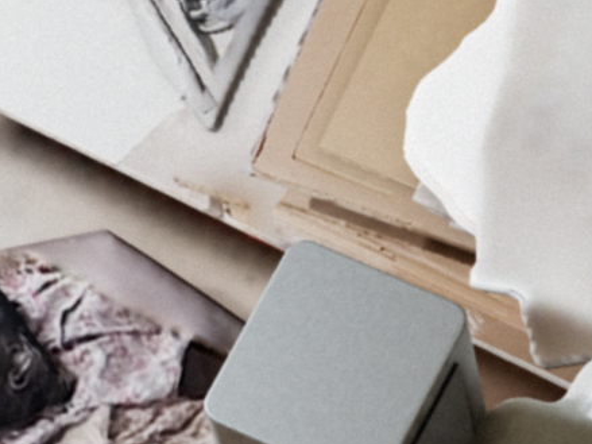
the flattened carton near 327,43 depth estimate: 4.20 m
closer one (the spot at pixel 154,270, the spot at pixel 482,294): the spot at pixel 482,294
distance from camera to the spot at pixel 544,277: 3.98 m
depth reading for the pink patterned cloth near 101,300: 4.94 m
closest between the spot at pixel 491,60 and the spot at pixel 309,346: the spot at pixel 309,346
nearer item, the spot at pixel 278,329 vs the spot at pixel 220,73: the spot at pixel 278,329
